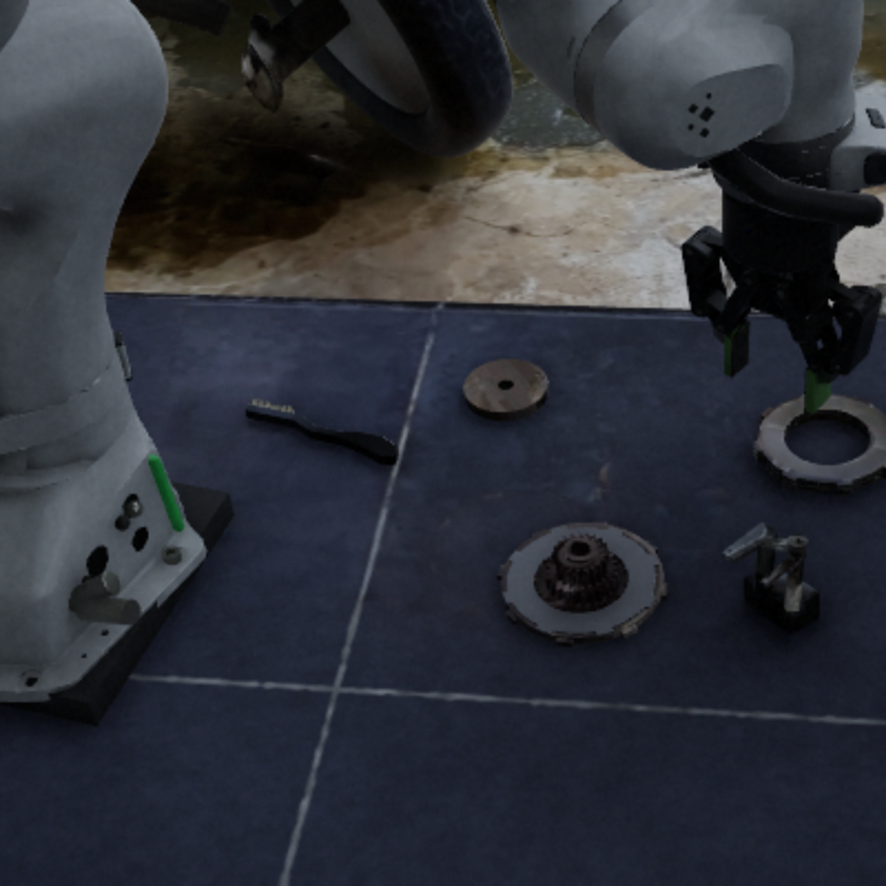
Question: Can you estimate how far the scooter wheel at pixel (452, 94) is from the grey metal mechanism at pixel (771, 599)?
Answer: ~0.75m.

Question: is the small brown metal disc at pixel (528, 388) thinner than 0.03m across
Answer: No.

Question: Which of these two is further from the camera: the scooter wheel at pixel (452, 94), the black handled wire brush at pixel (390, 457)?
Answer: The scooter wheel.

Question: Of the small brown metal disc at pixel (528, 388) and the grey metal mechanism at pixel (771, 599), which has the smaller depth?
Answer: The grey metal mechanism.

